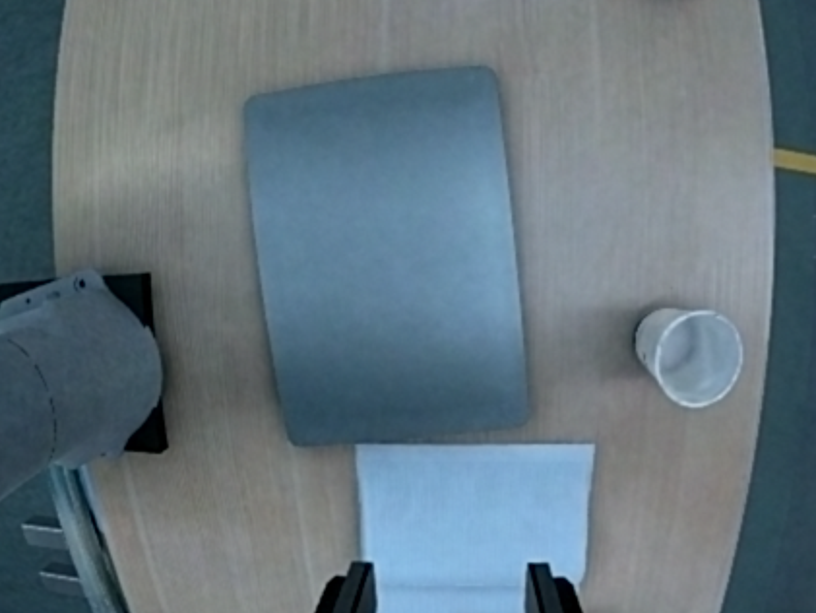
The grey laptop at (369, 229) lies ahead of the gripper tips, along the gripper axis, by 11.2 inches.
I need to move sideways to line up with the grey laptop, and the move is 2.8 inches to the left.
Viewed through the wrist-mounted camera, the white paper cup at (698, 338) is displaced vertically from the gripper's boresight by 1.5 inches up.
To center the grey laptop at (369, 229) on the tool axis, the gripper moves 2.8 inches to the left and 4.9 inches up.
